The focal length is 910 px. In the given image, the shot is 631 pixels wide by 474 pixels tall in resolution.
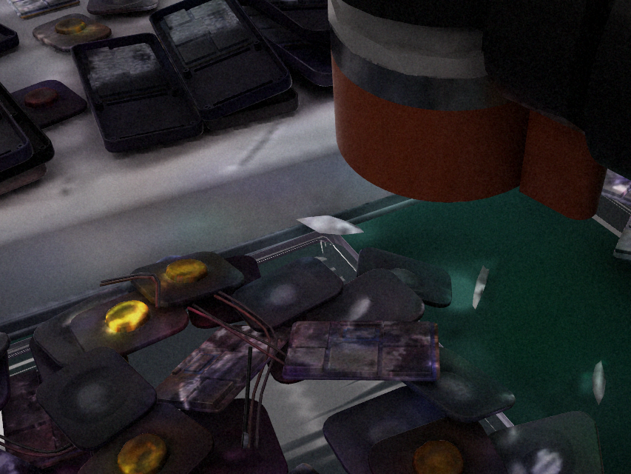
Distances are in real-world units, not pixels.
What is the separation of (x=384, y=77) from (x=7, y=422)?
24.6cm

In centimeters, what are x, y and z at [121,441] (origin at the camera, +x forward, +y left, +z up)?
(35.9, 7.6, -8.0)

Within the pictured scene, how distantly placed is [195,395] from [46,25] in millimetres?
332

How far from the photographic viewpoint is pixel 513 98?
0.718 ft

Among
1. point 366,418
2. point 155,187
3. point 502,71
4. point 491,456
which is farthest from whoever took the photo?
point 155,187

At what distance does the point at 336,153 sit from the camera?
1.551 ft

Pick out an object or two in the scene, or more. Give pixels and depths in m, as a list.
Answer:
- plate [209, 275]: 0.437 m
- heap board [320, 349]: 0.388 m

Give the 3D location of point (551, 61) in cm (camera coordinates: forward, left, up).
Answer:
(19.4, -5.0, 3.7)

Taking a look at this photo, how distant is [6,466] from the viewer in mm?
362

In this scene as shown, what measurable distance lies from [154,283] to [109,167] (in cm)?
7.5

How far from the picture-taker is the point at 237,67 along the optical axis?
0.506 meters

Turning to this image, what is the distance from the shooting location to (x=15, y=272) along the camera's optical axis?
17.39 inches

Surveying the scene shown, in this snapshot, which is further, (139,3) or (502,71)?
(139,3)

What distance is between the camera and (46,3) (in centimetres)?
64.0

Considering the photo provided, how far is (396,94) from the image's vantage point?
24.2 cm

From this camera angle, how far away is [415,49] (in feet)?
0.765

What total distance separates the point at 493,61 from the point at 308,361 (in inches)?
7.90

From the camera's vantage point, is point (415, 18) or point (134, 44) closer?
point (415, 18)
